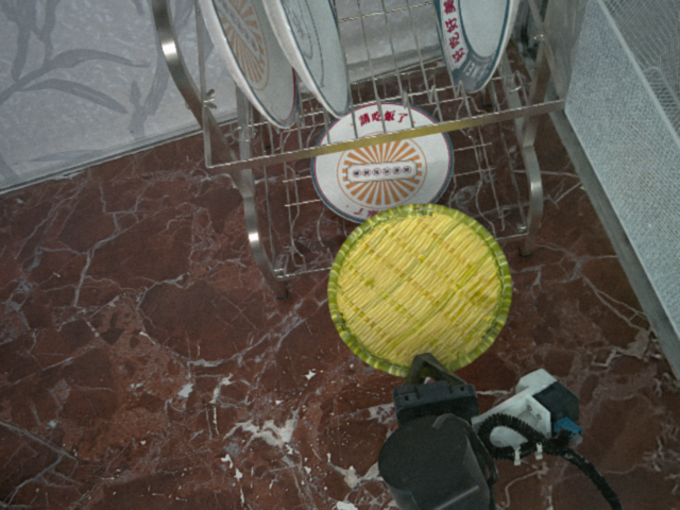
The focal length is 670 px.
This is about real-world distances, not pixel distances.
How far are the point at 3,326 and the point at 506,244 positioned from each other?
26.46 inches

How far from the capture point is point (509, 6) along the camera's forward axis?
18.98 inches

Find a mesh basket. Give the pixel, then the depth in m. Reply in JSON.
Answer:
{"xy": [602, 179], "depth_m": 0.648}

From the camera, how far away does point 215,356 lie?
0.840 metres

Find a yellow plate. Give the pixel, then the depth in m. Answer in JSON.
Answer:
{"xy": [460, 289], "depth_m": 0.663}

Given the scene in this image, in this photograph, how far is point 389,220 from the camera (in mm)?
698

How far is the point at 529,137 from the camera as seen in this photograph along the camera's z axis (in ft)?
2.326

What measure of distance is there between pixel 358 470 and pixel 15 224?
1.956 ft

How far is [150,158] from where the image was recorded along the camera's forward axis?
96.7 cm

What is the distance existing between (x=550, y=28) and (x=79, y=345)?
67.7cm

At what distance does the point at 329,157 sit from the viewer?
2.788 ft

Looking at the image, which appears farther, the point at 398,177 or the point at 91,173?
the point at 91,173

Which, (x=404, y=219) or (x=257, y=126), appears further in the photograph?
(x=257, y=126)

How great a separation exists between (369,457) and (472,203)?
0.347 meters

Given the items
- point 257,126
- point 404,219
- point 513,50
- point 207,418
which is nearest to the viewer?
point 404,219

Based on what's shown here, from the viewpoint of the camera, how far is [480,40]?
0.597 m

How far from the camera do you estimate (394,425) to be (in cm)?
77.9

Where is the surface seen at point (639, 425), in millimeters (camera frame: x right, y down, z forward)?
(333, 190, 744)

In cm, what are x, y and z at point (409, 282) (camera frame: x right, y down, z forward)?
(7.0, 2.7, 67.7)
